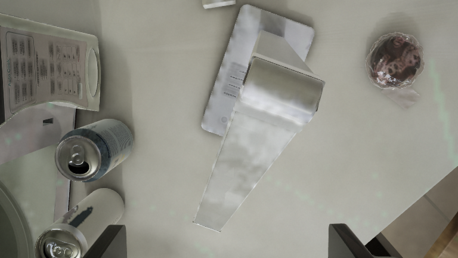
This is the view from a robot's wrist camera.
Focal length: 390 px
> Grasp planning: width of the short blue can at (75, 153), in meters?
Around 0.065 m across.
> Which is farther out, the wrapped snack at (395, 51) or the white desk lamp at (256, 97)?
Farther: the wrapped snack
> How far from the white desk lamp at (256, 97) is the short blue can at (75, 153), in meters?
They're about 0.341 m apart.
